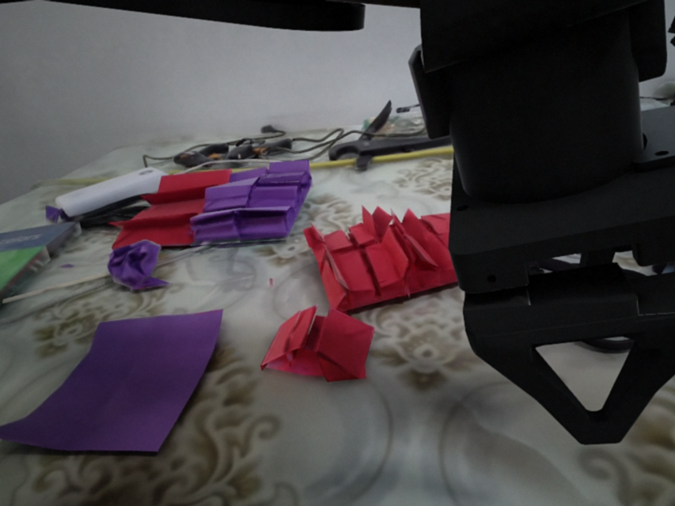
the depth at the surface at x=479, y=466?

24.7cm

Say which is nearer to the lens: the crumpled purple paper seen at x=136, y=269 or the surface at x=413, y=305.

the surface at x=413, y=305

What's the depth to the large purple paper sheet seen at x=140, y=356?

37.7cm

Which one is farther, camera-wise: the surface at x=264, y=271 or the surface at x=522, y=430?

the surface at x=264, y=271

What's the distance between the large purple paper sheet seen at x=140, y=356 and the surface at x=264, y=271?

14.1cm

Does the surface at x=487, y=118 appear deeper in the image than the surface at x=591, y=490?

no

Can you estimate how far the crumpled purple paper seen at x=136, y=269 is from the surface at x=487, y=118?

40.7cm

